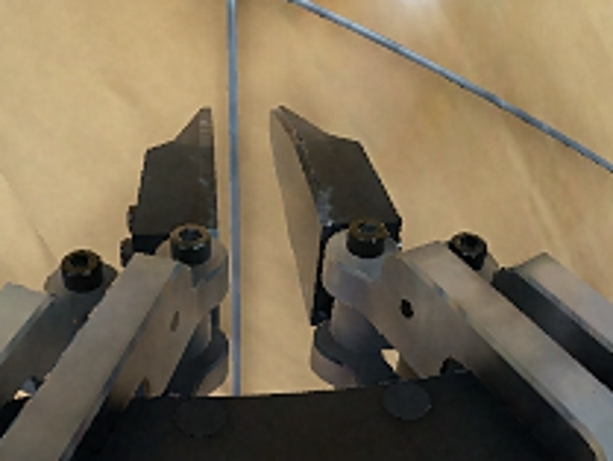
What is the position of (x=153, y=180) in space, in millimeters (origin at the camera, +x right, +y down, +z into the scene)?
(-24, -8, 87)

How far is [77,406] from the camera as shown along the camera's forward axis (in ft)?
0.133

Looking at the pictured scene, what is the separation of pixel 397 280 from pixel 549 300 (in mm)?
17

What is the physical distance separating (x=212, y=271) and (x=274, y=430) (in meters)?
0.025

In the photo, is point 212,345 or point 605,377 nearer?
point 605,377

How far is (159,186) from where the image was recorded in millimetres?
85

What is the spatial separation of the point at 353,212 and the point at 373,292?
0.73 inches

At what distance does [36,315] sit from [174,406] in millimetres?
16

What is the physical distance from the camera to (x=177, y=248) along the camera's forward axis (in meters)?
0.066

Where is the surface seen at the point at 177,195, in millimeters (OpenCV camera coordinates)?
(-20, -5, 84)

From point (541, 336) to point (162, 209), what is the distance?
0.179ft

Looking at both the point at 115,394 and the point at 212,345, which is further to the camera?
the point at 212,345

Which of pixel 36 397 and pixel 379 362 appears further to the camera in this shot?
pixel 379 362

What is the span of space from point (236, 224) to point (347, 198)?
7.0cm

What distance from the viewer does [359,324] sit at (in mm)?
77

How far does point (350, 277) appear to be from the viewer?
0.070 m

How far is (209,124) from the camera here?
11.1cm

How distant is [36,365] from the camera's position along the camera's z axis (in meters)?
0.050

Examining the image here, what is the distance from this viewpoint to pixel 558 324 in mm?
55

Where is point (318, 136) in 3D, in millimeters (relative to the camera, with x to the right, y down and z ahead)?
(2, -18, 105)

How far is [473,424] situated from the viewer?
0.048 meters
